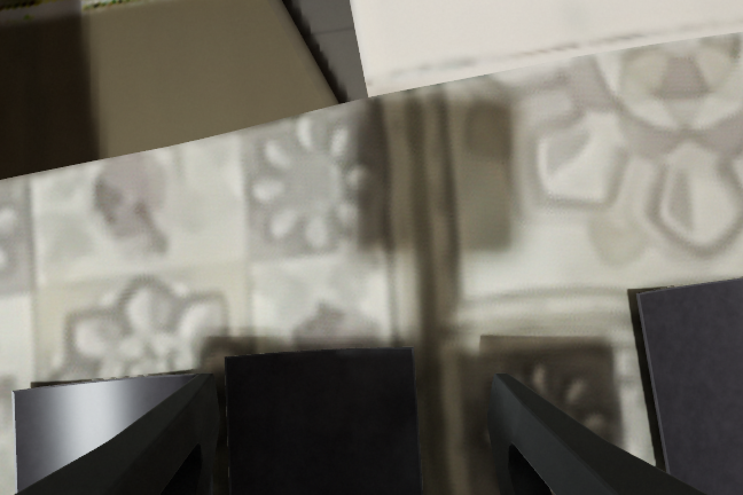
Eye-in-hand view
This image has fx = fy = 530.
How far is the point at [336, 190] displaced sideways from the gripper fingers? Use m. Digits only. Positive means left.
0.004

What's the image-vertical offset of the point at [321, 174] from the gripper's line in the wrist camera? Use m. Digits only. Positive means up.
0.034

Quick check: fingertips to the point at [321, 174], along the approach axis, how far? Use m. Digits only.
0.049

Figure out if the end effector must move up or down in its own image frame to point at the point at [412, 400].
down

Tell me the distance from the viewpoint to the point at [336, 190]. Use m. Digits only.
0.145

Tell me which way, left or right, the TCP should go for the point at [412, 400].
right

